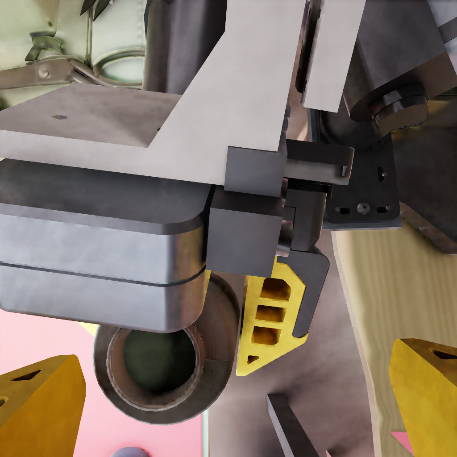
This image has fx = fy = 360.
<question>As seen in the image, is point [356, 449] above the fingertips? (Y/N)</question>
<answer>N</answer>
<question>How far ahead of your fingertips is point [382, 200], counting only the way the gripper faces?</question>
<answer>~242 mm</answer>
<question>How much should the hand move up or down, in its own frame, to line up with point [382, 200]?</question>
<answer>down: 54 mm</answer>
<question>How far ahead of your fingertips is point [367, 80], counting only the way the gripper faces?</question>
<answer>~172 mm</answer>
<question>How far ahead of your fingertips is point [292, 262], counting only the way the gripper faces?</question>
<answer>~35 mm</answer>
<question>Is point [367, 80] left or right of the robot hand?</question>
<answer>right</answer>
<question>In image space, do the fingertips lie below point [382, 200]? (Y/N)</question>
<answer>Y</answer>
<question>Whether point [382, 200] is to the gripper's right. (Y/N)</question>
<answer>Y</answer>
